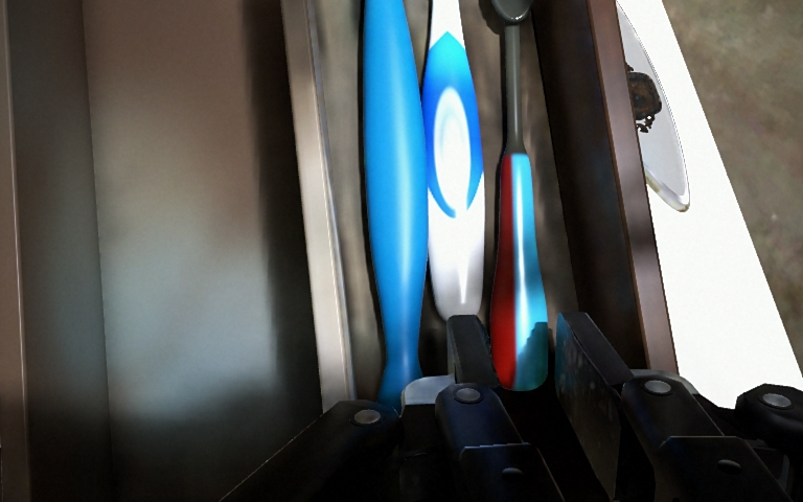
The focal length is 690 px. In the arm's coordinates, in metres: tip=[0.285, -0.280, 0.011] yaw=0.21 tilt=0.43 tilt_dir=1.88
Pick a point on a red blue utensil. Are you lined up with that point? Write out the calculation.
Red blue utensil: pixel (510, 314)
Where the gripper would land: (511, 350)
Error right in the image ≈ 0.001 m
Error up in the image ≈ 0.009 m
Image right, in the arm's axes = (cos(yaw), sin(yaw)) = (cos(0.21), sin(0.21)) = (0.978, 0.208)
Image up, in the arm's axes = (-sin(yaw), cos(yaw)) = (-0.208, 0.978)
Move = error right · image right + error up · image up = 0.001 · (0.978, 0.208) + 0.009 · (-0.208, 0.978) = (-0.001, 0.009) m
Goal = tip + move = (0.285, -0.280) + (-0.001, 0.009) = (0.284, -0.271) m
Distance to move = √((-0.001)² + 0.009²) = 0.009 m
Lined up (within 0.02 m)? 0.009 < 0.02, so yes
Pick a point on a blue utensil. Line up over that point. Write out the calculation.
Blue utensil: pixel (405, 211)
Where the gripper would land: (511, 350)
Error right in the image ≈ -0.025 m
Error up in the image ≈ 0.035 m
Image right, in the arm's axes = (cos(yaw), sin(yaw)) = (cos(0.21), sin(0.21)) = (0.978, 0.208)
Image up, in the arm's axes = (-sin(yaw), cos(yaw)) = (-0.208, 0.978)
Move = error right · image right + error up · image up = -0.025 · (0.978, 0.208) + 0.035 · (-0.208, 0.978) = (-0.032, 0.029) m
Goal = tip + move = (0.285, -0.280) + (-0.032, 0.029) = (0.253, -0.251) m
Distance to move = √((-0.032)² + 0.029²) = 0.043 m
Lined up before moving (within 0.02 m)? 0.043 ≥ 0.02, so no
